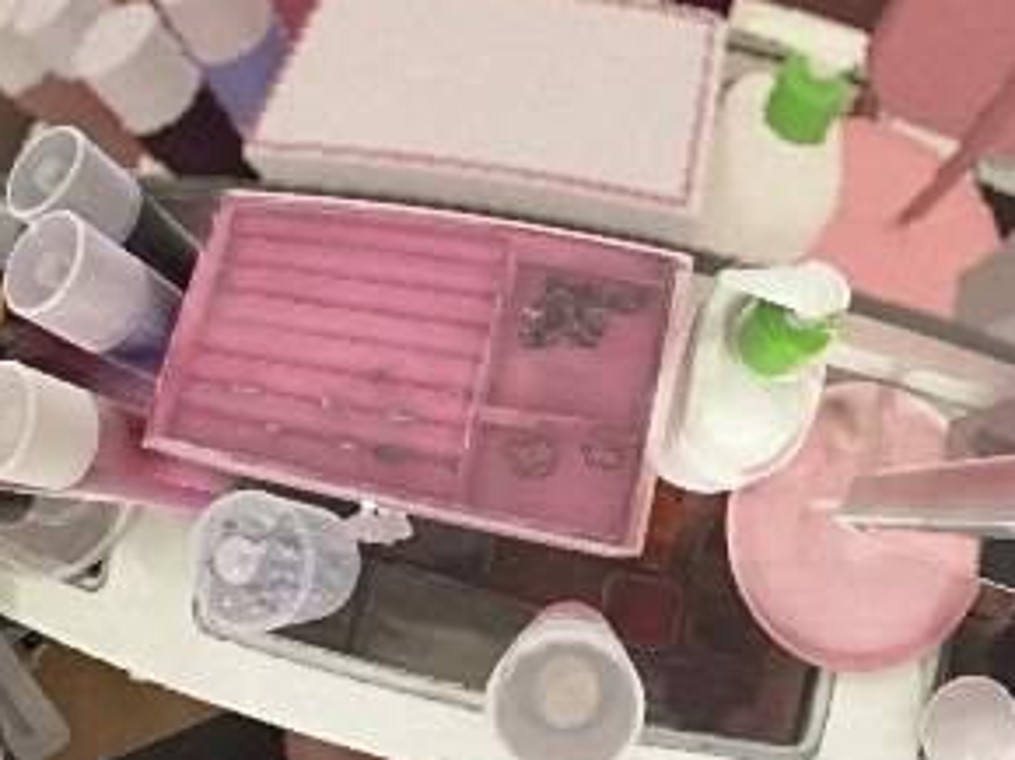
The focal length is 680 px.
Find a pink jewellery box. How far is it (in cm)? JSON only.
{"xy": [449, 351], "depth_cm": 28.9}
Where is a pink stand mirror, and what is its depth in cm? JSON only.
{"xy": [866, 548], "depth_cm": 37.2}
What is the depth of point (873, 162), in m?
0.20
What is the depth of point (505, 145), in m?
0.25
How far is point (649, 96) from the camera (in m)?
0.20
